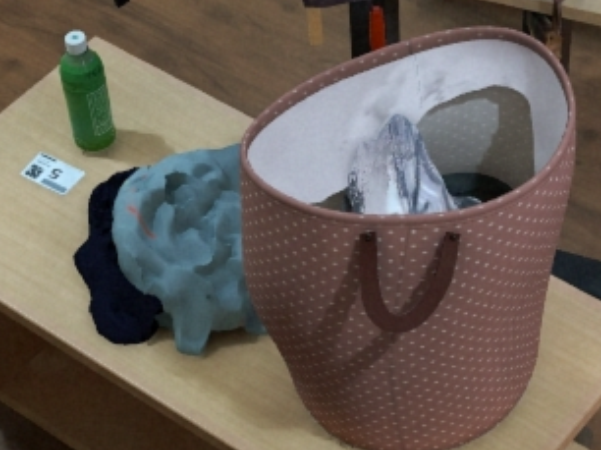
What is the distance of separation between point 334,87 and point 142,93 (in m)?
0.667

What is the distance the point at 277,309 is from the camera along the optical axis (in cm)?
224.2

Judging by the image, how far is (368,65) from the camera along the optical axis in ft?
7.596

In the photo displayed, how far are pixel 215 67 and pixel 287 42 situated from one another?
155mm

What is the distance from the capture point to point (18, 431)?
3040mm

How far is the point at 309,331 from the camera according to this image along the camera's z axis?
7.335 feet

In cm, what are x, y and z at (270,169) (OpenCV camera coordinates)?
(-3.7, -6.7, 225.5)

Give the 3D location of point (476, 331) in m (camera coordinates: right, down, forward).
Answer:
(0.212, 0.128, 2.235)

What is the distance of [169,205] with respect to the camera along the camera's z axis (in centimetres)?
259.3

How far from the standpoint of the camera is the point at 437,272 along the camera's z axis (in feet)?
6.859

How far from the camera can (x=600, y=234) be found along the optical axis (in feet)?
10.669

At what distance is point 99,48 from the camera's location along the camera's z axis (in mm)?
2990
